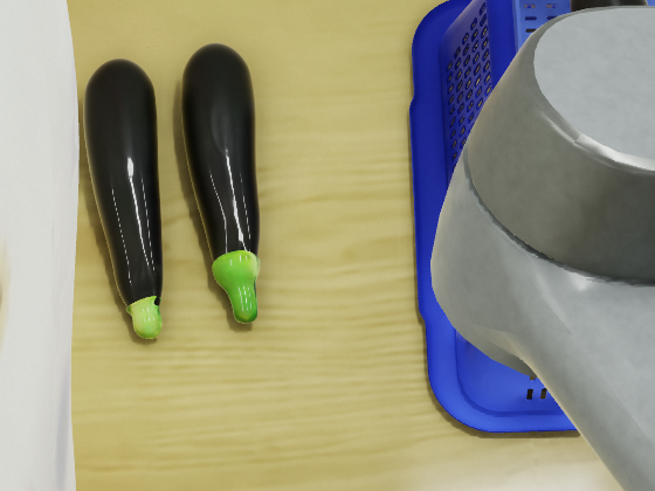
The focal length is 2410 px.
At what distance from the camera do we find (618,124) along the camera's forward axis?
0.78 m

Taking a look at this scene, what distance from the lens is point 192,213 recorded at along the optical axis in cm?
137.2

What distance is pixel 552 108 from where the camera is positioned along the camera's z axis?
2.553 ft

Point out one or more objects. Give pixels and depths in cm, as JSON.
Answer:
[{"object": "dark purple eggplant", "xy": [205, 122], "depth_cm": 135.1}]

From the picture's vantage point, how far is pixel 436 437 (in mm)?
1324

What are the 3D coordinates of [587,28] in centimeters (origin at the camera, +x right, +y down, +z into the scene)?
(8.6, -7.2, 80.7)

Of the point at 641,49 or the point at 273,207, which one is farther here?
the point at 273,207

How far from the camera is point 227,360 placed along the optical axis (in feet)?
4.39

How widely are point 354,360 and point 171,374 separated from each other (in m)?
0.10

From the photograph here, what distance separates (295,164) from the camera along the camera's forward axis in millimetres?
1386

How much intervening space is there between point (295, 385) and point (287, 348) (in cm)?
2.2

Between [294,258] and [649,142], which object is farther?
[294,258]

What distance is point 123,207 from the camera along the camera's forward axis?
1.33 m

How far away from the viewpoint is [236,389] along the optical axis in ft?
4.37

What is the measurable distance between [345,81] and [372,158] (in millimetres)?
52

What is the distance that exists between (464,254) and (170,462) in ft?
1.71

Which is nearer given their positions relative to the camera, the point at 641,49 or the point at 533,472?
the point at 641,49

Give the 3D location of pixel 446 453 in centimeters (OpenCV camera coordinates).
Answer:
(6.5, 11.4, 132.1)
